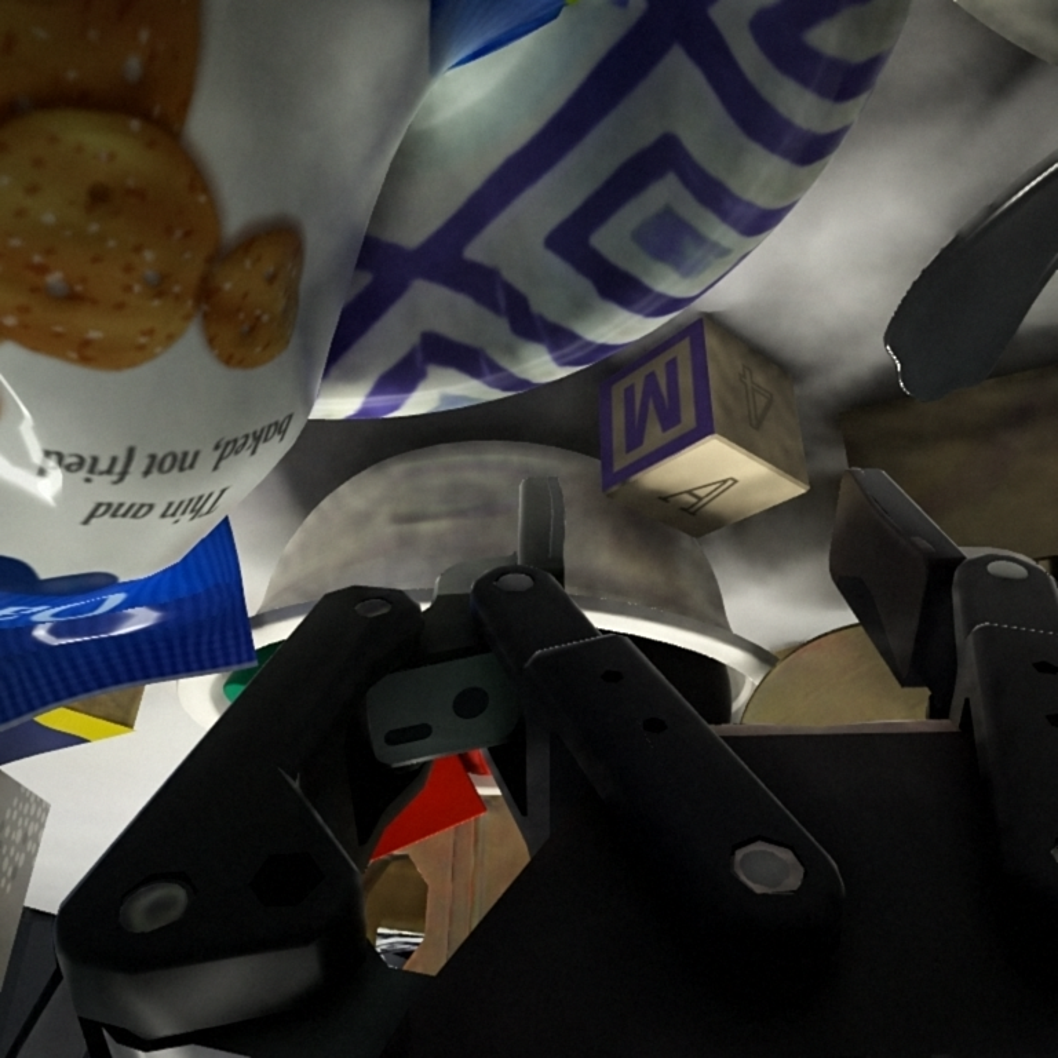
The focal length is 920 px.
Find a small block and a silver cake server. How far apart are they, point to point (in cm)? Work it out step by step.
Small block: pixel (668, 415), depth ≈ 18.5 cm
Silver cake server: pixel (978, 305), depth ≈ 14.0 cm
Offset in the image plane ≈ 4.2 cm
Depth offset = 18.5 - 14.0 = 4.5 cm
Distance = √(offset in the image plane² + depth offset²) = √(4.2² + 4.5²) = 6.2 cm
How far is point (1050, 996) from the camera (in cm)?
6.7
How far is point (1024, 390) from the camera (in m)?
0.199
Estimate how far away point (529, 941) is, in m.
0.073
